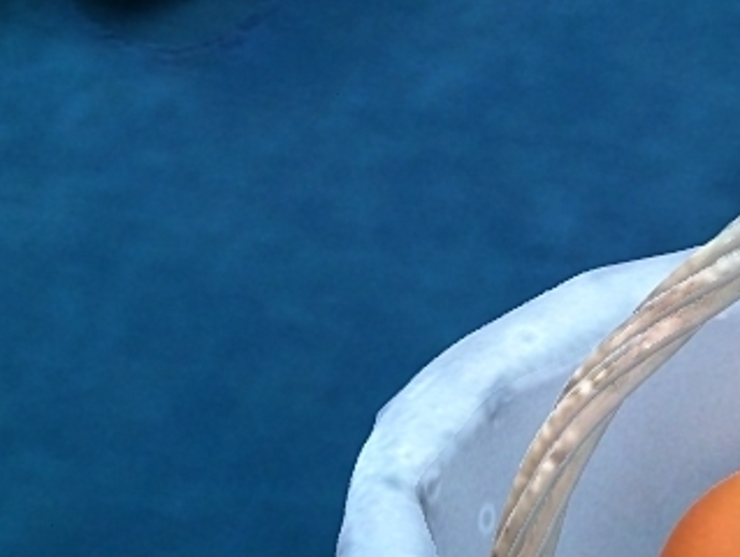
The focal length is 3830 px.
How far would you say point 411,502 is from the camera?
34.03 inches

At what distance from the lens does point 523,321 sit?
0.906m

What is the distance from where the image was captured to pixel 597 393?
760 millimetres

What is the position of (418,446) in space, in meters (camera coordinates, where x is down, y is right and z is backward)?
(0.038, 0.011, -0.876)

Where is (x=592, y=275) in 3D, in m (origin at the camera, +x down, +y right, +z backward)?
(-0.001, 0.053, -0.919)

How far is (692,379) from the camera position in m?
0.918

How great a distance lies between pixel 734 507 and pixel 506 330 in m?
0.068

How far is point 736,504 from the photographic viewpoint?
896 mm

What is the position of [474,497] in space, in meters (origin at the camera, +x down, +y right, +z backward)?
(0.051, 0.024, -0.890)

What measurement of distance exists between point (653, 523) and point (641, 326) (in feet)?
0.600

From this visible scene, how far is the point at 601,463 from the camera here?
0.917m

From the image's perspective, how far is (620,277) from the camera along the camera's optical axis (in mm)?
916

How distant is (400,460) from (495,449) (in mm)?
32

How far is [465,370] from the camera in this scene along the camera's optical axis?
89.4cm

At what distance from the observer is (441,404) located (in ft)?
2.907

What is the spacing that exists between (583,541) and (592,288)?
0.062 meters
